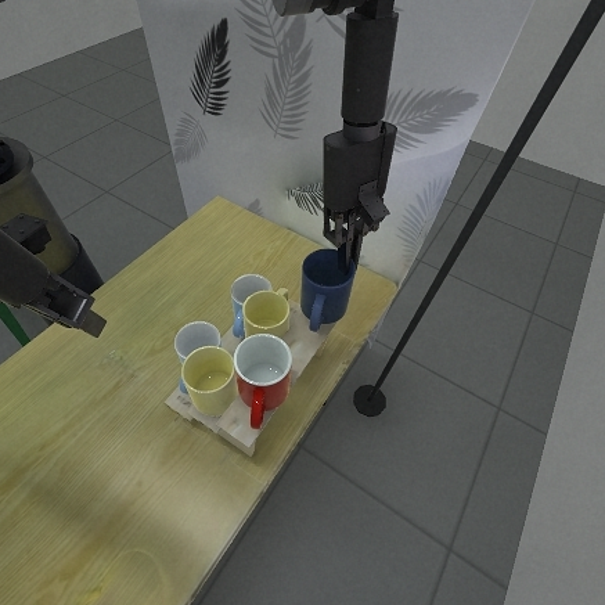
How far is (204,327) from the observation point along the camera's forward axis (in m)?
0.66

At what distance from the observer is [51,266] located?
0.79 meters

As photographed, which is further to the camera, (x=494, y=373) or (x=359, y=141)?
(x=494, y=373)

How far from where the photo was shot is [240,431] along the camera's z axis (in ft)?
1.72

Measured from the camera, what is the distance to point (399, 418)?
1488mm

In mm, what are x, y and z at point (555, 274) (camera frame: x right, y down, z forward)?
(1366, -147, 2043)

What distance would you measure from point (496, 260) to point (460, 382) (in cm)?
83.7

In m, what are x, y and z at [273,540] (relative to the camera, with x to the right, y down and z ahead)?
(-0.099, 0.802, 1.198)

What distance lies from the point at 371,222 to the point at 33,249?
0.35m

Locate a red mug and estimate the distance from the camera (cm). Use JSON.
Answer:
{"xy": [262, 395], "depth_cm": 47.8}

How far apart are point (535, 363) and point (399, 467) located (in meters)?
0.83

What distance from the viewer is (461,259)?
2066 millimetres

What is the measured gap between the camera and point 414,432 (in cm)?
145.9

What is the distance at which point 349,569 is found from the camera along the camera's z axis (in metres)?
1.17

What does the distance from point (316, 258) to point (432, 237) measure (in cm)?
176.4

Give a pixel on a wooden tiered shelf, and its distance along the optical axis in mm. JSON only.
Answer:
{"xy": [237, 414], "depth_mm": 540}

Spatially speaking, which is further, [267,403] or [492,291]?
[492,291]

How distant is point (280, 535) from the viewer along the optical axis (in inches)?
47.59

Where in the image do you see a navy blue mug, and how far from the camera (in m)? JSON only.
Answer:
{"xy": [319, 280], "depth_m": 0.628}

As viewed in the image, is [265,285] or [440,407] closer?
[265,285]
